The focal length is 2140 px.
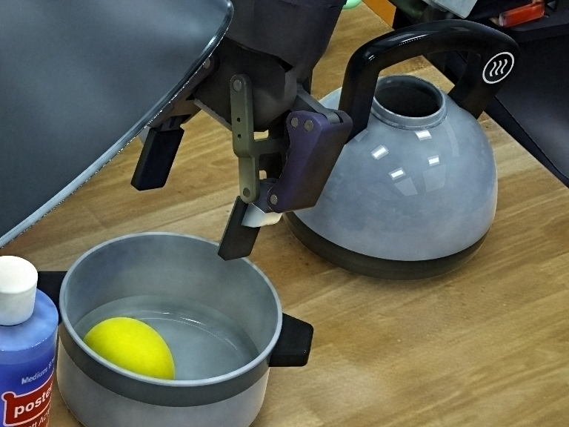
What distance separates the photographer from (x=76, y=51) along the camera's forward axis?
0.686m

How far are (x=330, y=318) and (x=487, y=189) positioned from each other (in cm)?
12.9

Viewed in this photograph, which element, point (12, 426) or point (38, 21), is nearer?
point (38, 21)

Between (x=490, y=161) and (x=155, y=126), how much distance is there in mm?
249

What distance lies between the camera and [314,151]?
1.108 m

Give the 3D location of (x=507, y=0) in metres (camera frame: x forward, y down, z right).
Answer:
(1.524, -0.151, 0.158)

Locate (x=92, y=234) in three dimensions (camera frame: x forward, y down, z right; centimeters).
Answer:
(131.7, 1.3, -11.8)

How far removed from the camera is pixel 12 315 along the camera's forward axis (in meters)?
1.033

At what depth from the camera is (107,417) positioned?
116.9 cm

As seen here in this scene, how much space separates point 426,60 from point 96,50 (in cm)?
84.2

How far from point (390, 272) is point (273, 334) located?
0.465 ft

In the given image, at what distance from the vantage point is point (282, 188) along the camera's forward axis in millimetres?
1121

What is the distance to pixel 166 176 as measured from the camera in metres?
1.209

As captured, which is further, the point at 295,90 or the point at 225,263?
the point at 225,263

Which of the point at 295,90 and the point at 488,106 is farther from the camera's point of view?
the point at 488,106

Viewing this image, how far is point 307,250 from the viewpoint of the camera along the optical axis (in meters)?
1.334

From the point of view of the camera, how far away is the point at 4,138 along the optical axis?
682mm

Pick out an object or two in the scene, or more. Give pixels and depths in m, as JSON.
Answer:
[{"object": "grey kettle", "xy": [422, 198], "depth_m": 1.291}]
